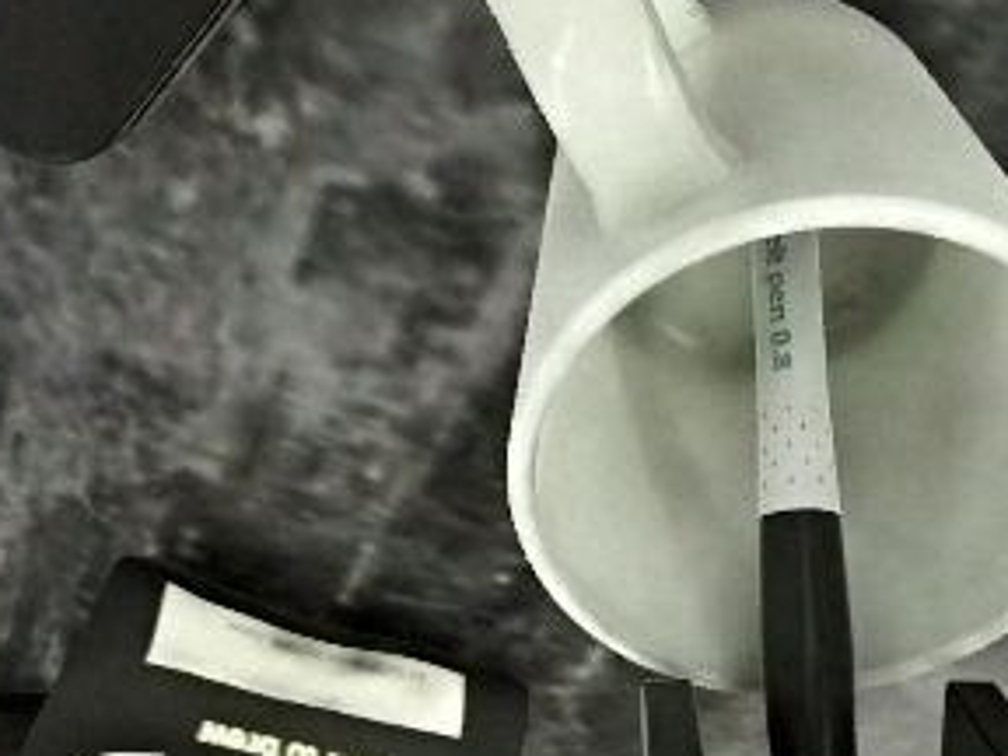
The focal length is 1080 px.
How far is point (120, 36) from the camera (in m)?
0.172
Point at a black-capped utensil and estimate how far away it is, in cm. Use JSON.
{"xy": [810, 698], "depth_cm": 15.0}
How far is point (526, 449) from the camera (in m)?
0.136
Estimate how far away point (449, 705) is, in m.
0.281
